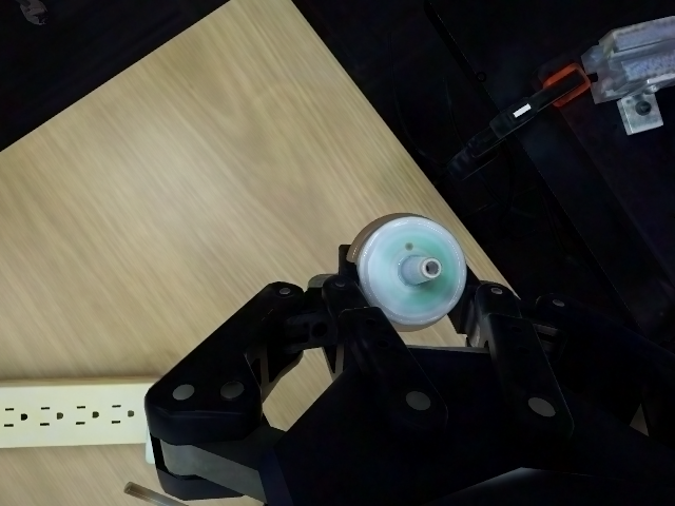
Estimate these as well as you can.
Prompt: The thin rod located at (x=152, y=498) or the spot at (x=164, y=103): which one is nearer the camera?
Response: The thin rod located at (x=152, y=498)

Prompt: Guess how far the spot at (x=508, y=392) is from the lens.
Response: 76 mm

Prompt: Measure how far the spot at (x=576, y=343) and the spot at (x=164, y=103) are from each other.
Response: 378 mm

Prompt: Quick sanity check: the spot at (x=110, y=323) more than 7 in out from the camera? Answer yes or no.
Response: Yes

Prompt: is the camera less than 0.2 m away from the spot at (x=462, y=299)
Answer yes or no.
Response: Yes

